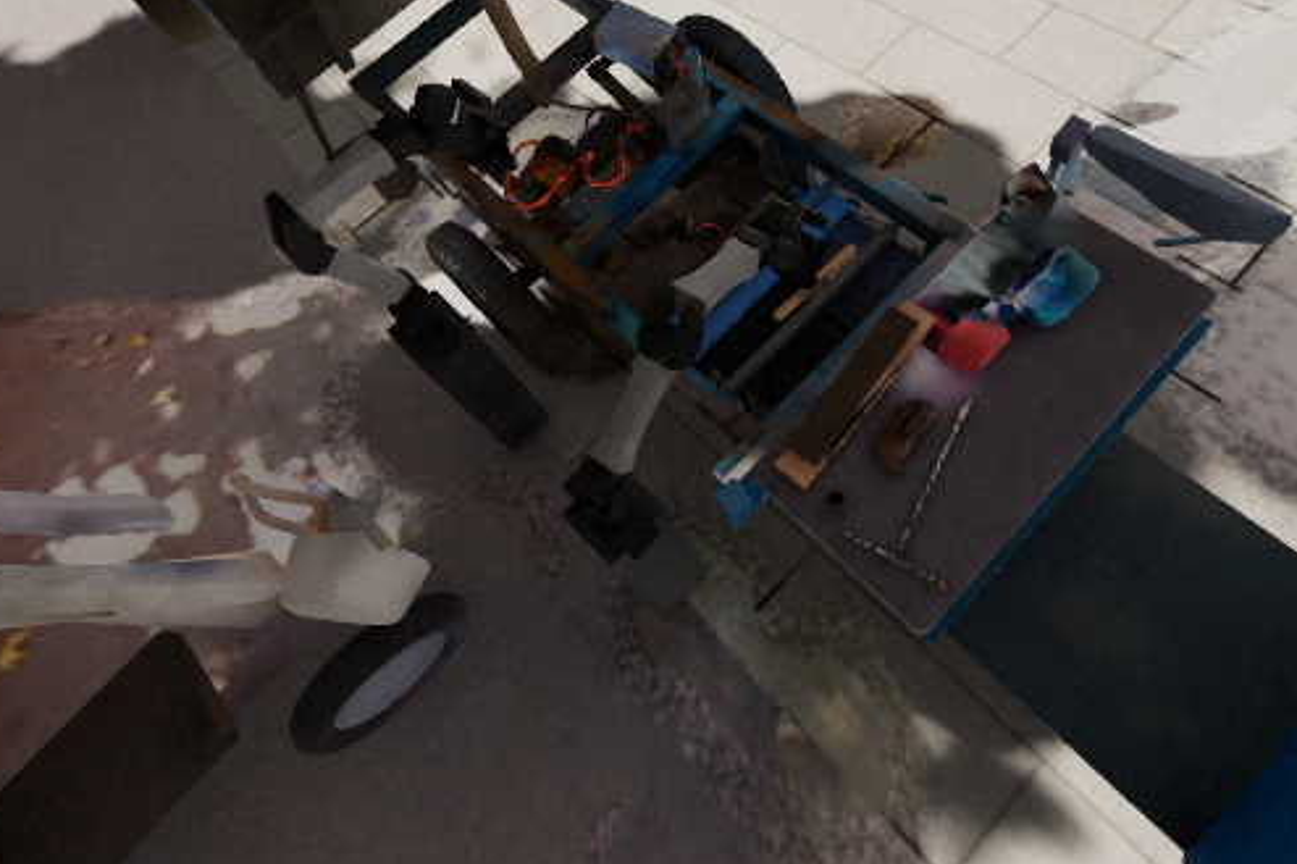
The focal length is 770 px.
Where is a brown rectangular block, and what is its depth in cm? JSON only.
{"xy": [865, 366], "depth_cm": 126.7}
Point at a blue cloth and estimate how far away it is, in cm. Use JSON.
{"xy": [1041, 298], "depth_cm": 125.0}
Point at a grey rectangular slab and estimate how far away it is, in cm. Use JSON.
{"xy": [983, 495], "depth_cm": 117.4}
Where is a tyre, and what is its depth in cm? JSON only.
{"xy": [492, 300], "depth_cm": 180.8}
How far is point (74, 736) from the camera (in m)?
1.72
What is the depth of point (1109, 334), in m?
1.24
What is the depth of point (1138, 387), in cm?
120.2
